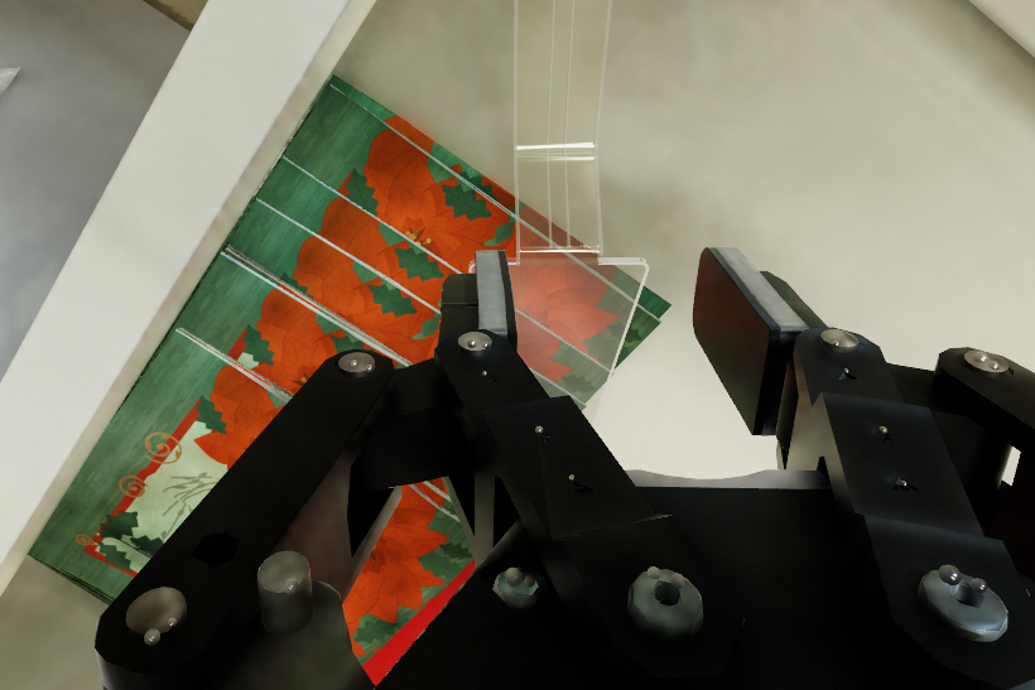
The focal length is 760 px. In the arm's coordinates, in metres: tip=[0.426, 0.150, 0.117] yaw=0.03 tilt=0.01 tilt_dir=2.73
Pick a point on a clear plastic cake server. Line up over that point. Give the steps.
Clear plastic cake server: pixel (582, 338)
Spot straight below the gripper: (566, 206)
Error right in the picture ≈ 0.006 m
Error up in the picture ≈ -0.040 m
Picture right, in the arm's axes = (cos(yaw), sin(yaw)) = (cos(0.03), sin(0.03)) = (1.000, 0.030)
Picture up, in the arm's axes = (-sin(yaw), cos(yaw)) = (-0.030, 1.000)
Move = error right × picture right + error up × picture up = 0.006 × (1.000, 0.030) + (-0.040) × (-0.030, 1.000) = (0.007, -0.040) m
New position = tip + move = (0.426, 0.150) + (0.007, -0.040) = (0.433, 0.110) m
Distance to move = √(0.007² + (-0.040)²) = 0.041 m
Lined up already (within 0.02 m)? 0.041 ≥ 0.02, so no
